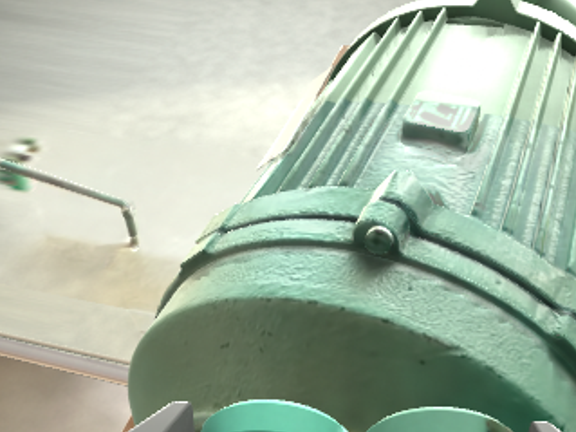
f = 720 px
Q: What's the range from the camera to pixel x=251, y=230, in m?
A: 0.256
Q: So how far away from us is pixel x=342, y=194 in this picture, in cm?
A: 25.3
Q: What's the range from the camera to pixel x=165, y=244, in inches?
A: 81.3
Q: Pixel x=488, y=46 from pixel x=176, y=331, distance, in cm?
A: 21.9
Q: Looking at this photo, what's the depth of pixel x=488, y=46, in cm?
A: 35.9
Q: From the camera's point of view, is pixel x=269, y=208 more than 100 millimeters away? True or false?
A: True.
